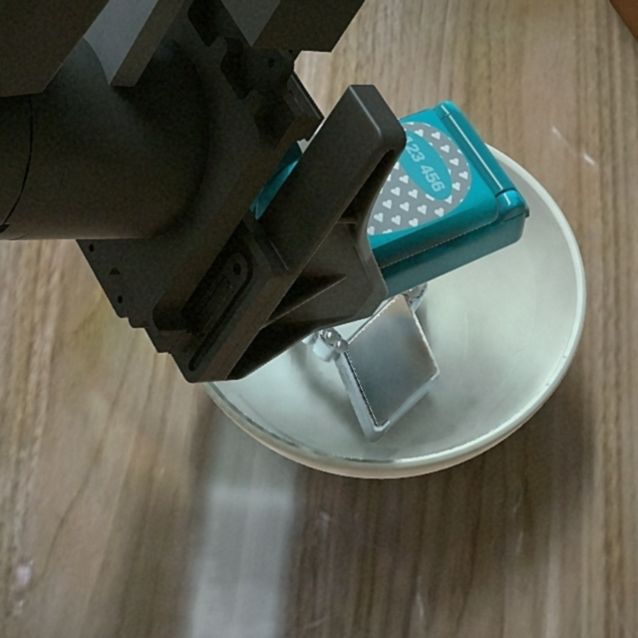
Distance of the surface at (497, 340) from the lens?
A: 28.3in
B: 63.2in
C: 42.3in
A
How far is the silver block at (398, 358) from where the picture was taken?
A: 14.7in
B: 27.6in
B
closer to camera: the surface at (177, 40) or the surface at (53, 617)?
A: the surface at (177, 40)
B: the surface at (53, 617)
A
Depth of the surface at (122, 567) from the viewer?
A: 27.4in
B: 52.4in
A
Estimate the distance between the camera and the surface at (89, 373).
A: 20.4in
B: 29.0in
B
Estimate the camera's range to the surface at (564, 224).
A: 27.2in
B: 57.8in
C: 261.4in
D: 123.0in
A
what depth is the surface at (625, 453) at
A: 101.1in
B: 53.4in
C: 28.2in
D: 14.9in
C
